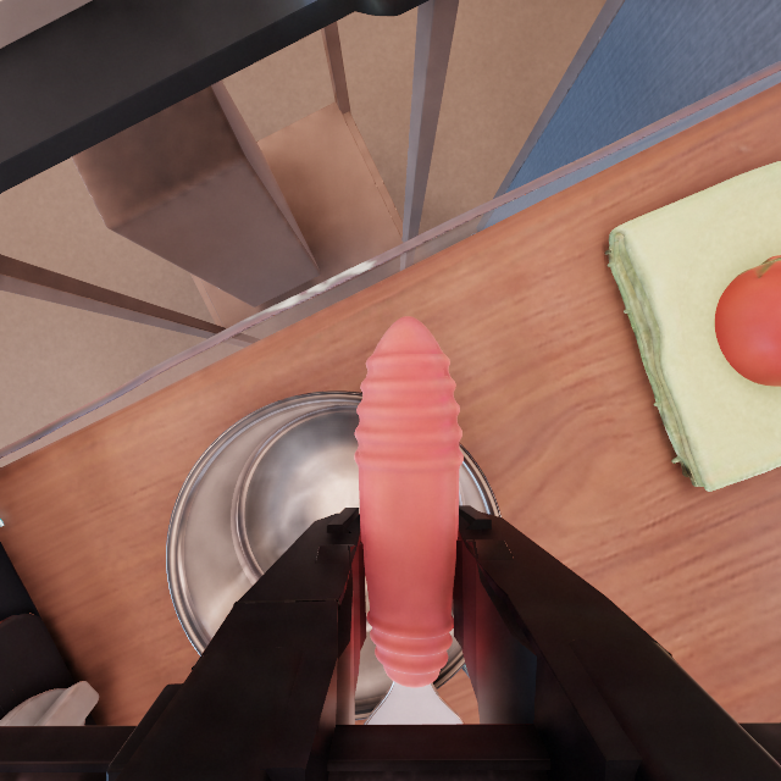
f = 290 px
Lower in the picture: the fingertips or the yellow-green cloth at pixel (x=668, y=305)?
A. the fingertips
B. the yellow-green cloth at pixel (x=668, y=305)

A

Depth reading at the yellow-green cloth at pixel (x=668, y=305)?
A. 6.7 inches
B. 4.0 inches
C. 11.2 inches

B

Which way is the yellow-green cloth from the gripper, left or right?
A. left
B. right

B

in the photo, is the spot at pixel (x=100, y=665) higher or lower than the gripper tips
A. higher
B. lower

B

